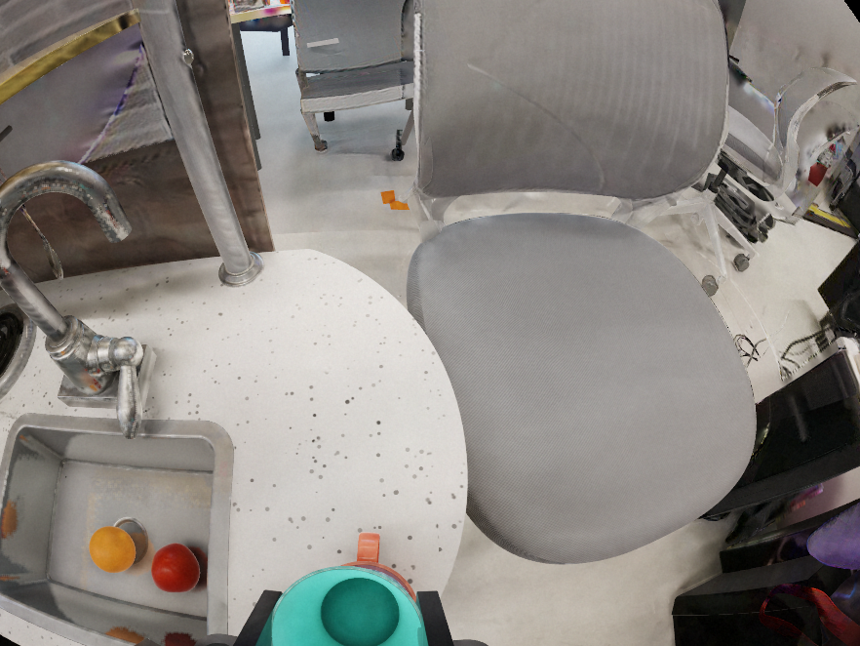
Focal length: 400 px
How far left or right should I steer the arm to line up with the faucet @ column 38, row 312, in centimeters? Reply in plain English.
Just about 21.7 cm left.
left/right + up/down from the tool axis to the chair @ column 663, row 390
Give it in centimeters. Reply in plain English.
Shift it 33.7 cm right and 5.4 cm up.
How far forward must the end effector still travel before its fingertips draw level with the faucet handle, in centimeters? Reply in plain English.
12.2 cm along the approach axis.
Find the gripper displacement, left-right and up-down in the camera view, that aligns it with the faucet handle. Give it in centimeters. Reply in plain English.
Adjust 16.9 cm left and 6.5 cm up.
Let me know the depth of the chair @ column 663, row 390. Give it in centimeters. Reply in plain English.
It's roughly 37.2 cm from the lens.
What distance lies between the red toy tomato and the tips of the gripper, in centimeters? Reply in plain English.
Close to 20.2 cm.
